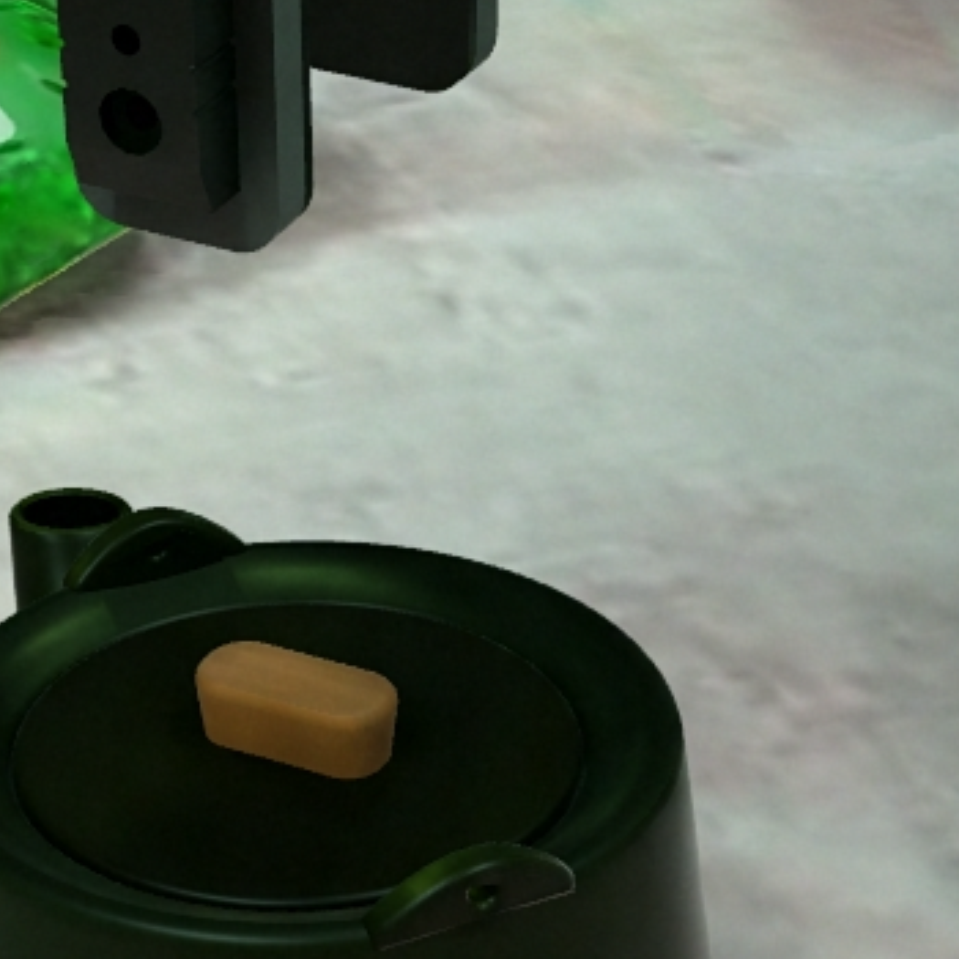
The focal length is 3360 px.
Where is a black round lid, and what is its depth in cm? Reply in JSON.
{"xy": [168, 795], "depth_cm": 33.9}
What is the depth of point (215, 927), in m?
0.314
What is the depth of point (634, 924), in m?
0.330
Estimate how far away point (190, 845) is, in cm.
33.0
